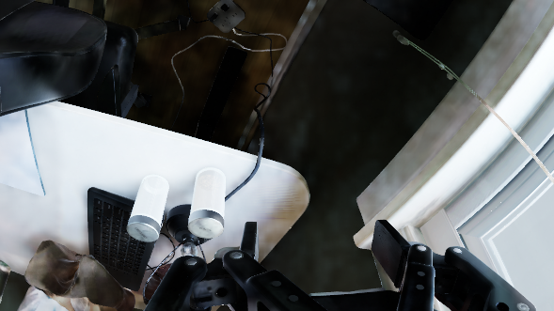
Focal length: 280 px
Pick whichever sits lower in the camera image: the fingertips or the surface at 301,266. the surface at 301,266
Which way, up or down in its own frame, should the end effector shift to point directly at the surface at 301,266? down
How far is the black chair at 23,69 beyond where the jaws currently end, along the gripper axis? ~3.1 centimeters
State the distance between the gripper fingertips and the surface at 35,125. ~39.9 centimeters
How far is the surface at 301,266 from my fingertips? ~37.6 centimeters
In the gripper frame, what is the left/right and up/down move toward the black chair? left by 24.4 centimeters, up by 12.6 centimeters
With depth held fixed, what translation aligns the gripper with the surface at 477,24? right by 23.8 centimeters, up by 20.3 centimeters
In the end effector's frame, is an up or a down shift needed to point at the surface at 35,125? up
